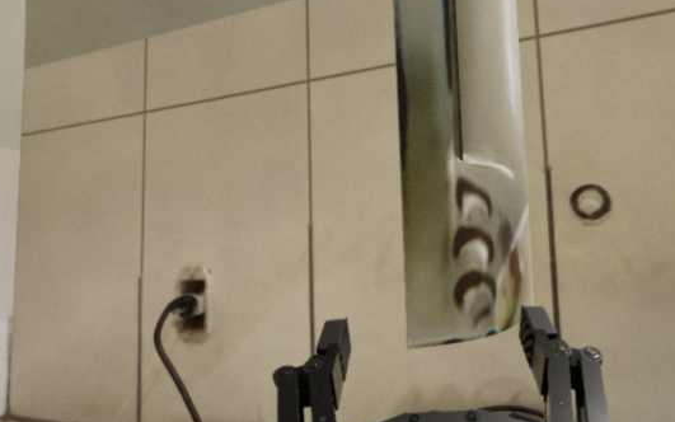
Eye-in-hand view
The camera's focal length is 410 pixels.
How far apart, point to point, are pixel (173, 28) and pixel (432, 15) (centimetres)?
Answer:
About 69 centimetres.
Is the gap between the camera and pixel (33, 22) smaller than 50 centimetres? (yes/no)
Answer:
No.
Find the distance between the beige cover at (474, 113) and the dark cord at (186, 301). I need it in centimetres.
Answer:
About 56 centimetres.
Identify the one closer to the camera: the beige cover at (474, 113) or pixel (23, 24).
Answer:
The beige cover at (474, 113).
